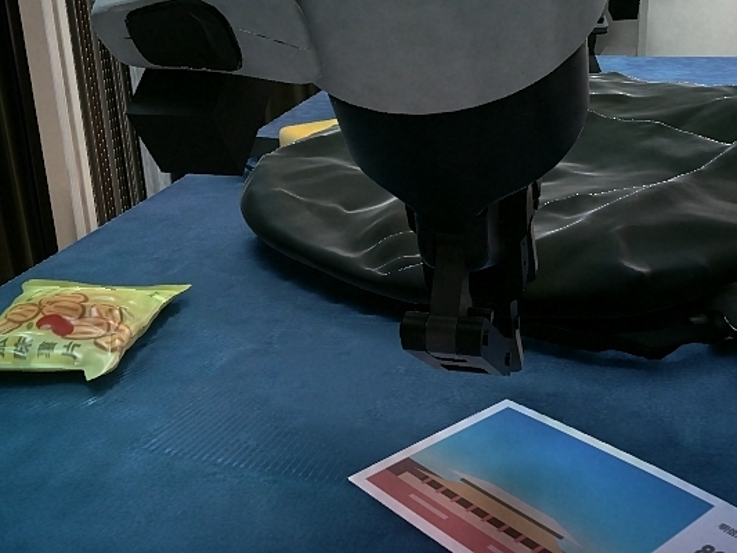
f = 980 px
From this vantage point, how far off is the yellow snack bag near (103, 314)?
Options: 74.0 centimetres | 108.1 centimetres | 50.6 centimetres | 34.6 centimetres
50.6 centimetres
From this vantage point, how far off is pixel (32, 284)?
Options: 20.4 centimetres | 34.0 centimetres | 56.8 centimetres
56.8 centimetres
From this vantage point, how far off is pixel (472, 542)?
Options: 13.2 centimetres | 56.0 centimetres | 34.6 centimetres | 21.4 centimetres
34.6 centimetres
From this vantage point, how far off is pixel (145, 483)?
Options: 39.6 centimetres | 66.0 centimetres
39.6 centimetres
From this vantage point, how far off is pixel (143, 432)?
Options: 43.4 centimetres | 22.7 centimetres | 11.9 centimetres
43.4 centimetres
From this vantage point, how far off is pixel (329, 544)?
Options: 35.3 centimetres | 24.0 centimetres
35.3 centimetres
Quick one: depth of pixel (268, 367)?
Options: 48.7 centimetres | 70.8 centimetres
48.7 centimetres
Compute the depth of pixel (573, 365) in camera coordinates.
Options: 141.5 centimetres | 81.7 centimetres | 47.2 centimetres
47.2 centimetres
